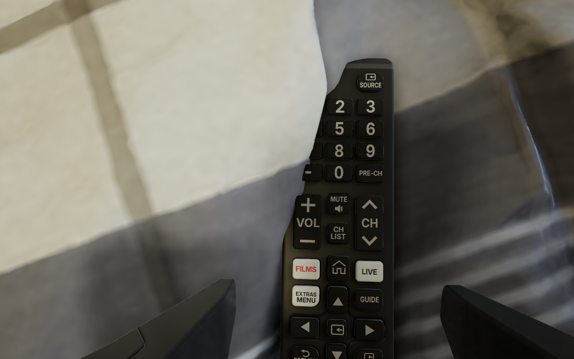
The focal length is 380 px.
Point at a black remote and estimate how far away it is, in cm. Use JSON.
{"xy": [331, 283], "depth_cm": 14.4}
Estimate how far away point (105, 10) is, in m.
0.131
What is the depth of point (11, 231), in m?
0.134
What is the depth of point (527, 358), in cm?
6.9
